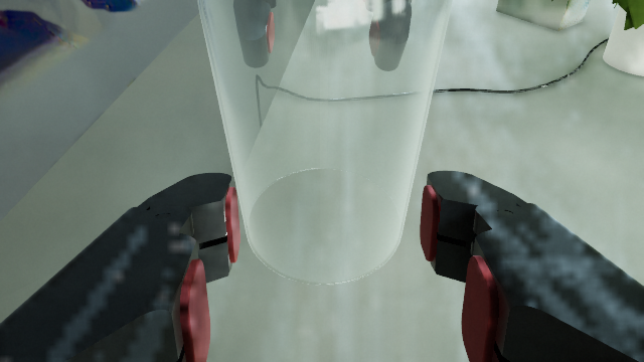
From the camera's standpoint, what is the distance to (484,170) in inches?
16.62

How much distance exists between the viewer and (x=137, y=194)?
145.5cm

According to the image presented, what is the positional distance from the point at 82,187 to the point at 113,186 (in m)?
0.12

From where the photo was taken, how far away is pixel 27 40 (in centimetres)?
142.4

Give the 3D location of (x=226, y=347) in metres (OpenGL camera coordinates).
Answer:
(-0.069, -0.121, -0.277)

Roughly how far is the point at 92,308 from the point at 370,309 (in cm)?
23.8

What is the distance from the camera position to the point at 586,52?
64.9cm

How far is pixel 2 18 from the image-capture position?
1.32m

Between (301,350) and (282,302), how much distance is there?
0.138 feet

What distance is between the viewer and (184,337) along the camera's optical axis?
0.11 metres

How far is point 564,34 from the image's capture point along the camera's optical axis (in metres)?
0.71

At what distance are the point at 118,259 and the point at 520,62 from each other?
673 millimetres

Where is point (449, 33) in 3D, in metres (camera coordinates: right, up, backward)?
(0.239, 0.277, -0.713)

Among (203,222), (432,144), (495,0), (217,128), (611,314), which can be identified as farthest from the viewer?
(217,128)

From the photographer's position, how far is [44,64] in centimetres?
150.9

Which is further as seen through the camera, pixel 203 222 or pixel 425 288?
pixel 425 288

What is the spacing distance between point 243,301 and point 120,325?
228 millimetres

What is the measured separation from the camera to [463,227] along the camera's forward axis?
165 mm

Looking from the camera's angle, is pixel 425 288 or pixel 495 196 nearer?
pixel 495 196

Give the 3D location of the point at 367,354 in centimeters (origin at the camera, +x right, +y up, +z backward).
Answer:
(3.3, -12.5, -27.3)

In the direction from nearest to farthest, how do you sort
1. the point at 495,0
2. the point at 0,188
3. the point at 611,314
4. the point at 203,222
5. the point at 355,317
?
1. the point at 611,314
2. the point at 203,222
3. the point at 355,317
4. the point at 495,0
5. the point at 0,188

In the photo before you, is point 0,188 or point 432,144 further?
point 0,188

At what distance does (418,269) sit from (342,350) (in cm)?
9.6
